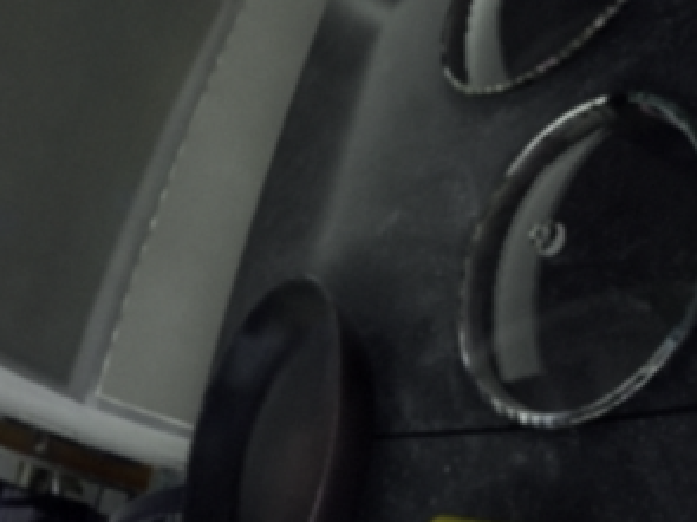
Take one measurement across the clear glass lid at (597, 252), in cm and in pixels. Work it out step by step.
Physical size ~ 16.1 cm
Edges: (513, 422), (673, 103)
Size in the image = sqrt((673 - 513)**2 + (422 - 103)**2) = 357 px
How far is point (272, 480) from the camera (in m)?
0.482
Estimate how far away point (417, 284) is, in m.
0.432
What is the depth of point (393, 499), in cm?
35.7
